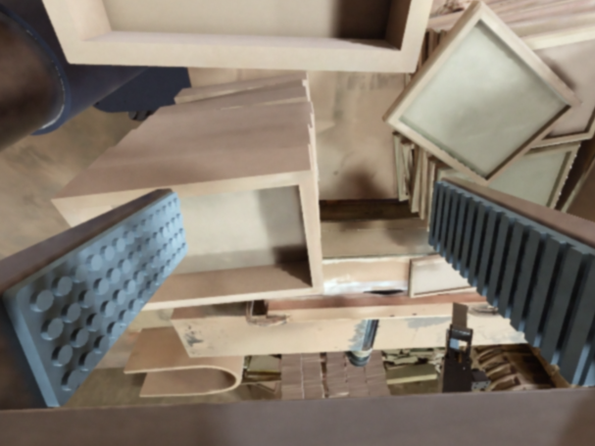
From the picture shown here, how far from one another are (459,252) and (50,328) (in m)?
0.091

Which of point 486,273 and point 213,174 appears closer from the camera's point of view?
point 486,273

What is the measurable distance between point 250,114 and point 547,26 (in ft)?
1.047

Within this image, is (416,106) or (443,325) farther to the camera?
(443,325)

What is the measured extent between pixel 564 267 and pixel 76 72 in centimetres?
49.5

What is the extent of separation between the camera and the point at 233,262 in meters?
0.295

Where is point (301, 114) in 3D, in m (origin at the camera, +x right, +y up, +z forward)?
(0.004, 0.104, 0.286)

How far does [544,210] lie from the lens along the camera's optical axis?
0.205ft

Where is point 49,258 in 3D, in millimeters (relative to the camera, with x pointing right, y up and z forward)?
(-42, -6, 51)

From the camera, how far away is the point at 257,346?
0.936m

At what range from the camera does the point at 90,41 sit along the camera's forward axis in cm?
14.6

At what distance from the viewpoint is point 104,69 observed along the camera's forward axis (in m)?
0.433

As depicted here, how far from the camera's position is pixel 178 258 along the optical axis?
96mm

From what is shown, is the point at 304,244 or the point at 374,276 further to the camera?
the point at 374,276

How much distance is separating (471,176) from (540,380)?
5.135ft

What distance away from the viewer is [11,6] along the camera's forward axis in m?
0.320

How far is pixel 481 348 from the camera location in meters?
1.563
